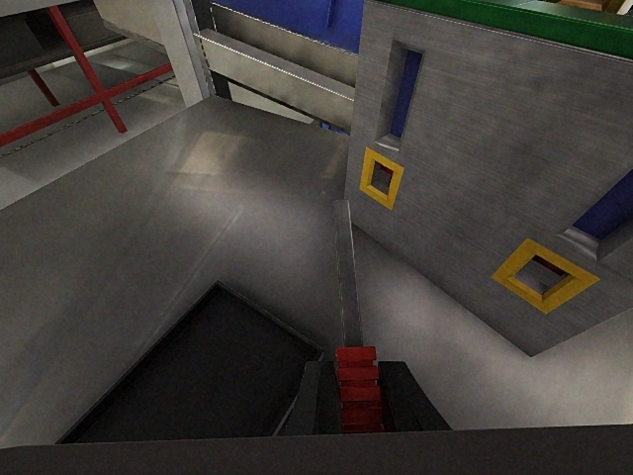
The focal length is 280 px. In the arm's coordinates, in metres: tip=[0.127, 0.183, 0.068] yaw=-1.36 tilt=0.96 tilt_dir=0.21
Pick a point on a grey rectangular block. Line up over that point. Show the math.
Grey rectangular block: at (533, 118)
Spot straight below the gripper: (348, 392)
Offset right in the picture ≈ 0.068 m
Offset up in the picture ≈ 0.075 m
Picture right, in the arm's axes = (cos(yaw), sin(yaw)) = (cos(-1.36), sin(-1.36)) = (0.209, -0.978)
Picture up, in the arm's axes = (-sin(yaw), cos(yaw)) = (0.978, 0.209)
Move = offset right × picture right + offset up × picture up = 0.068 × (0.209, -0.978) + 0.075 × (0.978, 0.209) = (0.088, -0.051) m
Goal = tip + move = (0.127, 0.183) + (0.088, -0.051) = (0.215, 0.132) m
Length of the move = √(0.088² + (-0.051)²) = 0.102 m
Already lined up (within 0.02 m)? 0.102 ≥ 0.02, so no
